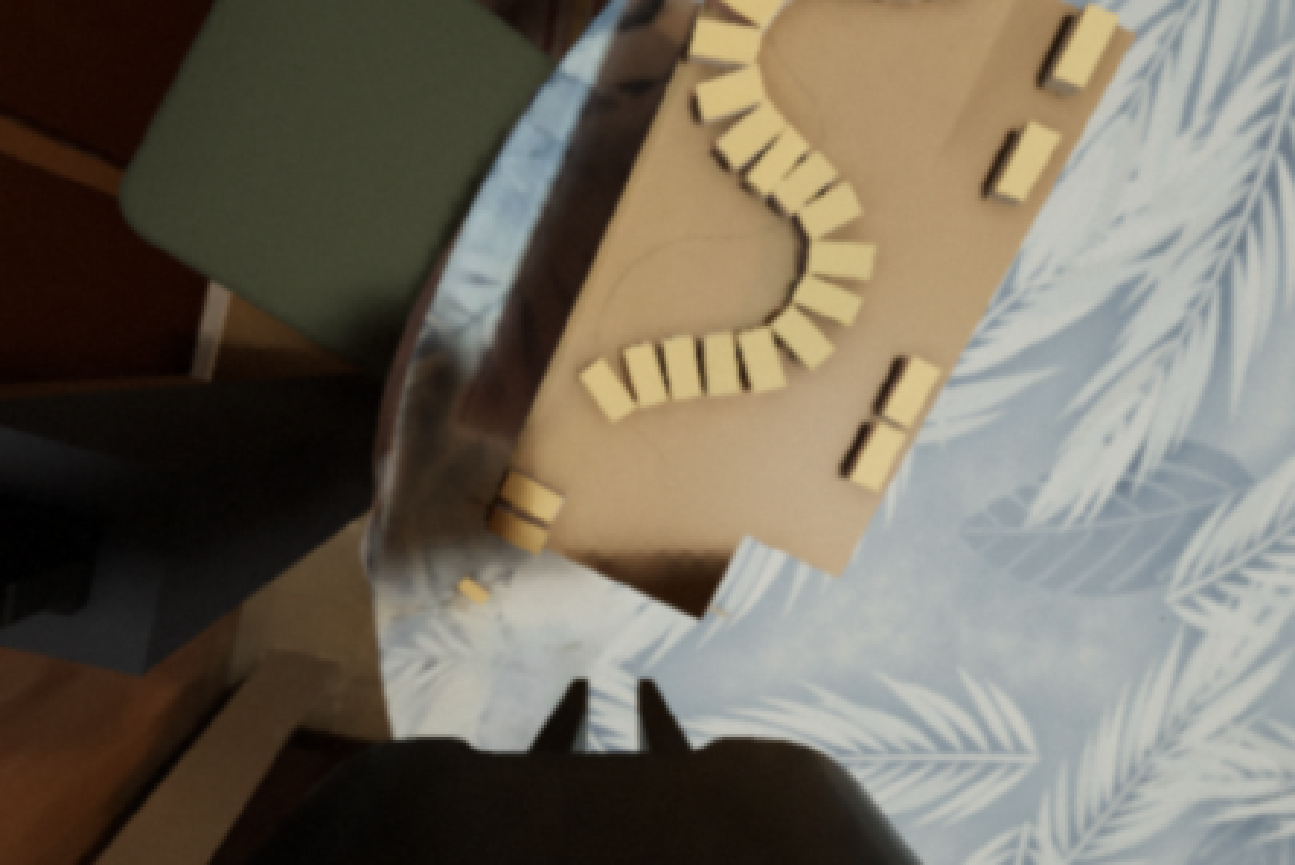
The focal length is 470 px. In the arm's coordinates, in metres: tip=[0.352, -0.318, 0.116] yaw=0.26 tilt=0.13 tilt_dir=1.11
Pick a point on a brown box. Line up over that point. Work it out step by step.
Brown box: at (973, 65)
Going straight down, the gripper lands at: (595, 504)
Error right in the image ≈ 0.108 m
Error up in the image ≈ 0.180 m
Image right, in the arm's axes = (cos(yaw), sin(yaw)) = (cos(0.26), sin(0.26)) = (0.966, 0.257)
Image up, in the arm's axes = (-sin(yaw), cos(yaw)) = (-0.257, 0.966)
Move = error right * image right + error up * image up = 0.108 * (0.966, 0.257) + 0.180 * (-0.257, 0.966) = (0.058, 0.202) m
New position = tip + move = (0.352, -0.318) + (0.058, 0.202) = (0.410, -0.116) m
Distance to move = sqrt(0.058^2 + 0.202^2) = 0.210 m
Lined up to begin with (within 0.02 m)? 0.210 >= 0.02, so no
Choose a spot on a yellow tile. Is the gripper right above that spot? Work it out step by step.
Yellow tile: at (720, 91)
Going straight down, the gripper lands at: (595, 504)
Error right in the image ≈ 0.035 m
Error up in the image ≈ 0.173 m
Image right, in the arm's axes = (cos(yaw), sin(yaw)) = (cos(0.26), sin(0.26)) = (0.966, 0.257)
Image up, in the arm's axes = (-sin(yaw), cos(yaw)) = (-0.257, 0.966)
Move = error right * image right + error up * image up = 0.035 * (0.966, 0.257) + 0.173 * (-0.257, 0.966) = (-0.011, 0.176) m
New position = tip + move = (0.352, -0.318) + (-0.011, 0.176) = (0.341, -0.142) m
Distance to move = sqrt((-0.011)^2 + 0.176^2) = 0.176 m
Lined up (within 0.02 m)? 0.176 >= 0.02, so no
